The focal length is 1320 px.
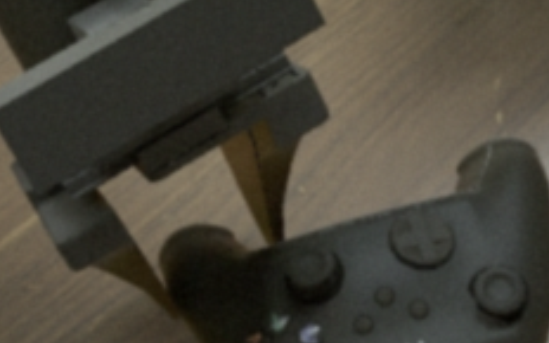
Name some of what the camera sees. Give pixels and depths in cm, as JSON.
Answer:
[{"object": "black controller", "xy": [460, 270], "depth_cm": 48.0}]

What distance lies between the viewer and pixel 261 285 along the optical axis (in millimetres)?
487

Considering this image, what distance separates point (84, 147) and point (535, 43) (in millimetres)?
316

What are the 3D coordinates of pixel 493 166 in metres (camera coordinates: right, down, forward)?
(0.084, -0.002, 0.509)

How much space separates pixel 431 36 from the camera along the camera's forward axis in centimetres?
61.9

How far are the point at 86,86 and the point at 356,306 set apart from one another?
0.17 meters

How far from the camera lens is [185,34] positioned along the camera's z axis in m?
0.35

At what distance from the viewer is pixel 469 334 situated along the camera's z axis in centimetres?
46.9

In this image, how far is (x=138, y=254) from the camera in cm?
45.6

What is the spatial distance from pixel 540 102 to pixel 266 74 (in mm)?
216

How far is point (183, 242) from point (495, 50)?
0.19 m

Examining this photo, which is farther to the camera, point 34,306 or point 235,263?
point 34,306

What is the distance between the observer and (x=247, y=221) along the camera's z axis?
59.0 centimetres

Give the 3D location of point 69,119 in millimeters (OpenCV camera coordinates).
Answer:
(-53, -14, 345)

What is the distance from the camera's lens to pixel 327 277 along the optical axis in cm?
47.1

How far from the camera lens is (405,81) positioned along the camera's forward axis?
61.0 centimetres
